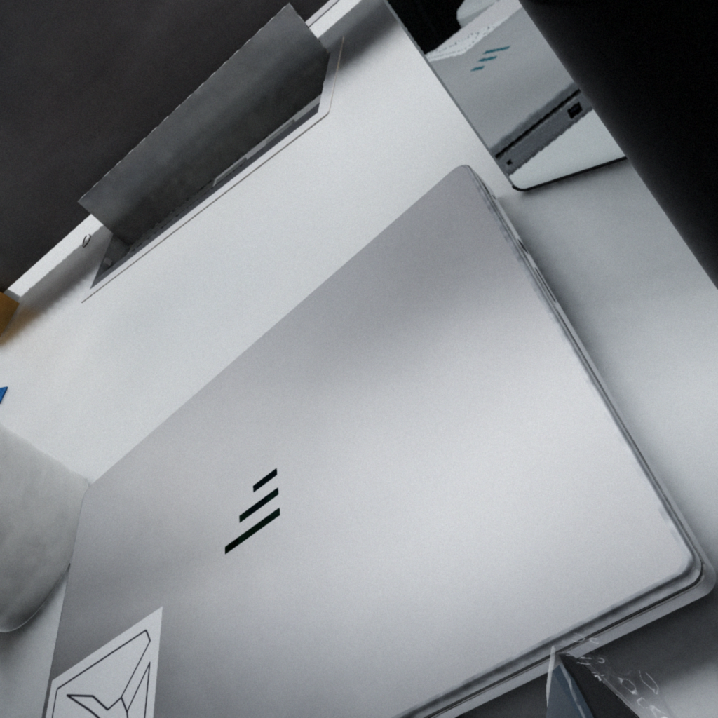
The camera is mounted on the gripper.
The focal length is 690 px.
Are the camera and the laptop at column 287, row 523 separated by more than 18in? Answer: no
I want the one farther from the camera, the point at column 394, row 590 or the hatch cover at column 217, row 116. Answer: The hatch cover at column 217, row 116, it's more distant.
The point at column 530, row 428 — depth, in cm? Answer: The camera is 22.7cm from the point at column 530, row 428.
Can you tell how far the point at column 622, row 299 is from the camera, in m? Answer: 0.259m, roughly.
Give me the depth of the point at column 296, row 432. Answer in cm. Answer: 31.9cm from the camera.
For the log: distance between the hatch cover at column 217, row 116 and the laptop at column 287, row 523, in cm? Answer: ~52.0cm
